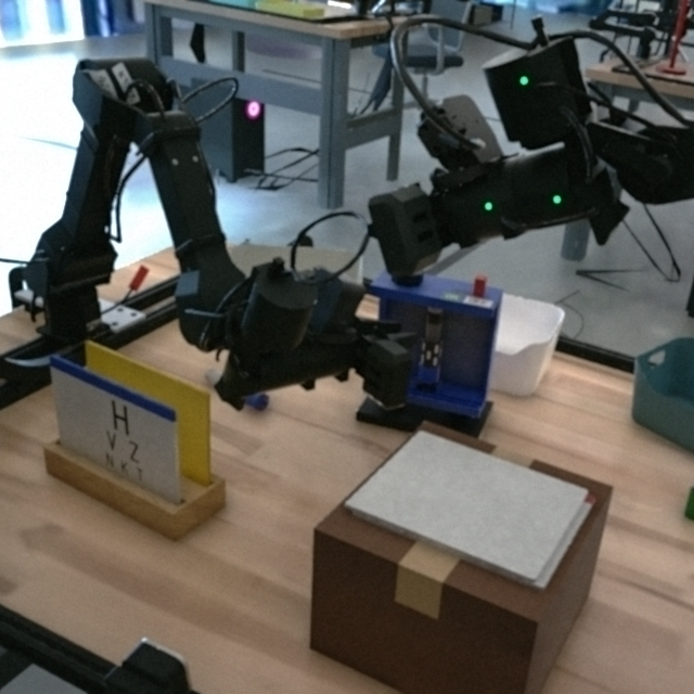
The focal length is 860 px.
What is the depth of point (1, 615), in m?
0.707
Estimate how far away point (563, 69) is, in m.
0.590
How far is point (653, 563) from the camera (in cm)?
84.8
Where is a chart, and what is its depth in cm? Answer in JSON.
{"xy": [103, 432], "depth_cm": 81.7}
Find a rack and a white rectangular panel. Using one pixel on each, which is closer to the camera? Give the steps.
Rack: at (108, 495), depth: about 82.5 cm
White rectangular panel: at (466, 503), depth: about 68.2 cm
Depths: 68.2 < 82.5
Closer: white rectangular panel
